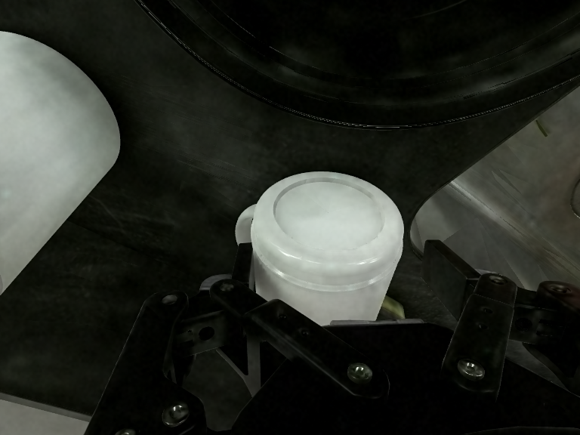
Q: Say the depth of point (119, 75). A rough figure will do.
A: 14 cm.
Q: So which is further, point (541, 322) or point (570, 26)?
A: Point (541, 322).
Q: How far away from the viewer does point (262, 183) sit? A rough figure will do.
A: 18 cm.
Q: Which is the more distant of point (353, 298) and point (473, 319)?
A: Point (353, 298).
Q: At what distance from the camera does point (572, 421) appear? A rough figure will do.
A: 7 cm.
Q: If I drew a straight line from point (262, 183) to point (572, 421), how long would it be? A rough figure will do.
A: 15 cm.
